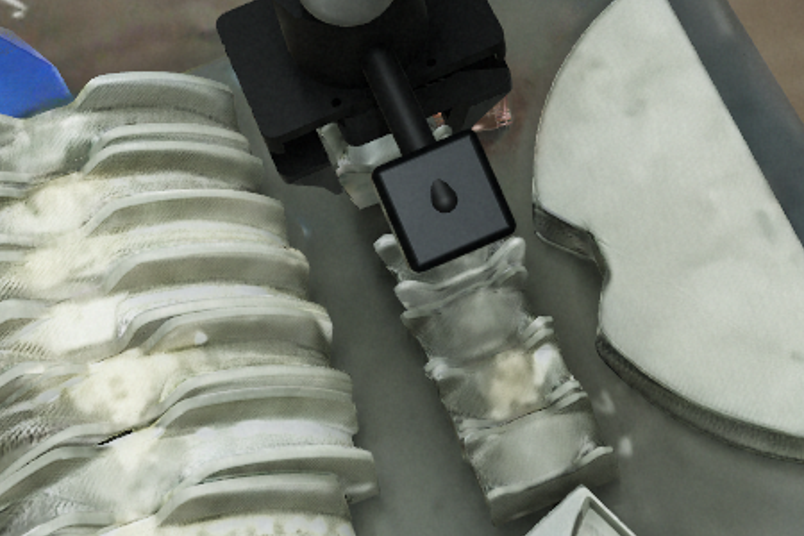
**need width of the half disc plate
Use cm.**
9.0 centimetres

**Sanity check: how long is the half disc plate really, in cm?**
20.4 centimetres

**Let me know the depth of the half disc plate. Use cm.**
75.9 centimetres

